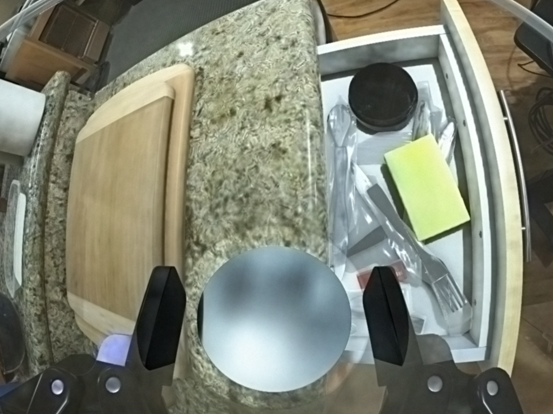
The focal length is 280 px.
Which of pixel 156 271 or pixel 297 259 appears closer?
pixel 156 271

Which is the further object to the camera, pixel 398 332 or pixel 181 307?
pixel 181 307

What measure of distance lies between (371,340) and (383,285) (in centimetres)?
2.3

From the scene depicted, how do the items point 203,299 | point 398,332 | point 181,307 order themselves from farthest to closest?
point 203,299 → point 181,307 → point 398,332

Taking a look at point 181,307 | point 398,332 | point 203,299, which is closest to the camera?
point 398,332

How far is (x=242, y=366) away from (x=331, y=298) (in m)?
0.047

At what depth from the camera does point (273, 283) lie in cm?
11.9

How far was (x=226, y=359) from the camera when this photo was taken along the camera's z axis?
4.01 inches

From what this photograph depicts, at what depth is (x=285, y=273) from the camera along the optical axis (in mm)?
121

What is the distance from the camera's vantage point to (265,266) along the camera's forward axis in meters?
0.123

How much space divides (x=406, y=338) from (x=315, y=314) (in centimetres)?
5.0

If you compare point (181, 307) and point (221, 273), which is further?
point (221, 273)

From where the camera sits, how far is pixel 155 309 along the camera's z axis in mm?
74

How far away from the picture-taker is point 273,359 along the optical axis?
4.02 inches

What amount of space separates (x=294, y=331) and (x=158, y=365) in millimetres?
58

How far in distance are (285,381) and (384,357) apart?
44 mm

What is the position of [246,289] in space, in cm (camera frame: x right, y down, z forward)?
(-1.3, 3.6, 11.7)

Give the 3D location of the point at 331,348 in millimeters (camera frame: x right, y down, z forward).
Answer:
(22, 59, 104)

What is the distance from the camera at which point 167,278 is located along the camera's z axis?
0.274ft

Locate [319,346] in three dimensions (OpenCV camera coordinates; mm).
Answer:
(18, 58, 105)

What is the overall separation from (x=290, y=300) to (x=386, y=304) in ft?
0.157

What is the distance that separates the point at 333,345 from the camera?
105mm

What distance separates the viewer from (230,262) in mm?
124
